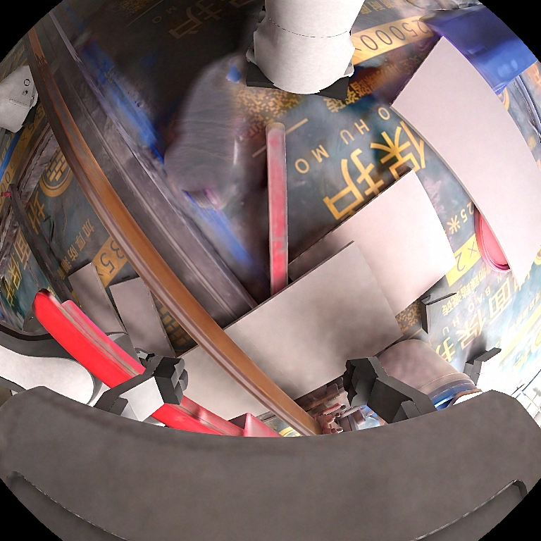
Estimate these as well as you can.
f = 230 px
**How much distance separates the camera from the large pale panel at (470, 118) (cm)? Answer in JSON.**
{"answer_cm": 28.5}

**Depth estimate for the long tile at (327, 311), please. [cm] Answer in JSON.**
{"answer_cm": 37.8}

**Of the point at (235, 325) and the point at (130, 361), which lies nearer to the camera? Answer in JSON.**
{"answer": "point at (130, 361)"}

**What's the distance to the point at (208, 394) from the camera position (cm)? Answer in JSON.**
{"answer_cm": 44.3}

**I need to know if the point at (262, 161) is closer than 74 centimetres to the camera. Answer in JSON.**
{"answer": true}

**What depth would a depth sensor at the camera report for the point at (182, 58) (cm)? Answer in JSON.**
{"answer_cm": 29.5}

